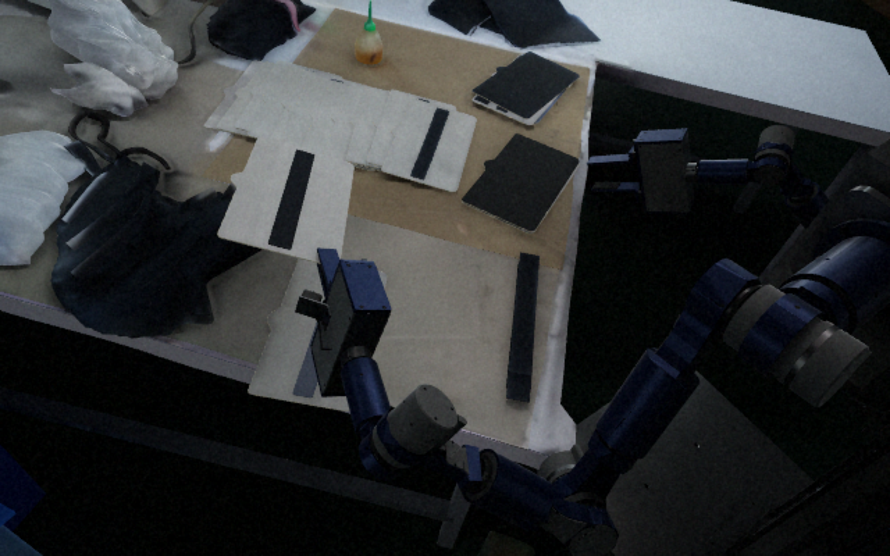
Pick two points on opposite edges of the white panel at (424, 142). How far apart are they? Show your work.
Physical span ≈ 17.2 cm
Edges: (390, 132), (466, 155)
Span in pixels = sqrt((466 - 390)^2 + (155 - 132)^2) = 79 px
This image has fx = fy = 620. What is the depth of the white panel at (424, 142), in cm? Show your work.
Depth = focal length * physical span / span in pixels = 620 * 17.2 / 79 = 135.0 cm
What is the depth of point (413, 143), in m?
1.341
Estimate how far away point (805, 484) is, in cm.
141.3
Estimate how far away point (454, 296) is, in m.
1.092
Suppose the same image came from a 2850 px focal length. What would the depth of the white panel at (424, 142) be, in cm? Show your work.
Depth = focal length * physical span / span in pixels = 2850 * 17.2 / 79 = 620.5 cm
